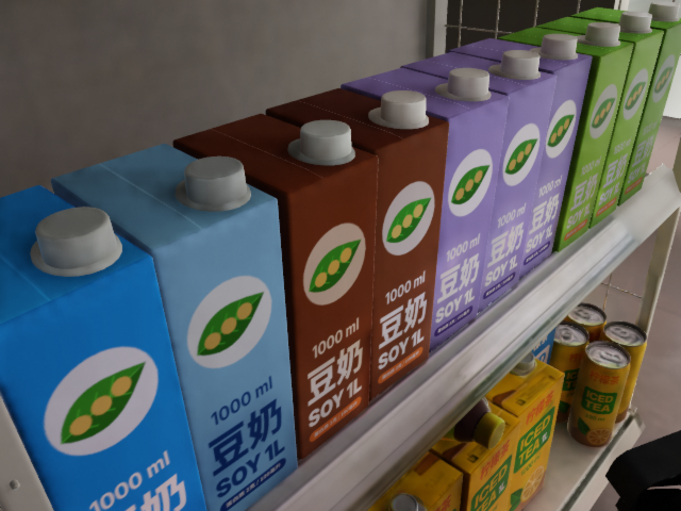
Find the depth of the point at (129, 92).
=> About 584 mm.
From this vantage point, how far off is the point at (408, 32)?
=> About 848 mm.
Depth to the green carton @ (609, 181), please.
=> About 579 mm.
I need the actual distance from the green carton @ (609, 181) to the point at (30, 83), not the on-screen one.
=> About 543 mm.
